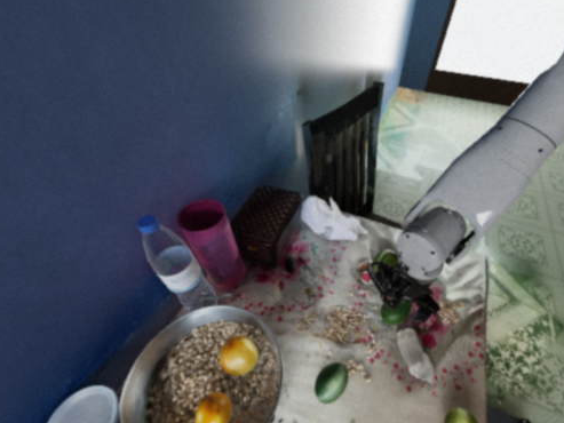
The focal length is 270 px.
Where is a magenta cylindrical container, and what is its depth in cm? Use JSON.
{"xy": [219, 261], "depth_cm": 64.6}
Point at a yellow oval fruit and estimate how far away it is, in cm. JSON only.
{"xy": [243, 350], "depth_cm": 52.4}
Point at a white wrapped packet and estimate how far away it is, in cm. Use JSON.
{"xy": [413, 359], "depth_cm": 61.1}
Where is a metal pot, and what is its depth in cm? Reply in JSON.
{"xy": [156, 349], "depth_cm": 54.9}
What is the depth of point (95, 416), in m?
0.457
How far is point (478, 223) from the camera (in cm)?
38.6
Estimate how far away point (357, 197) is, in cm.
129.6
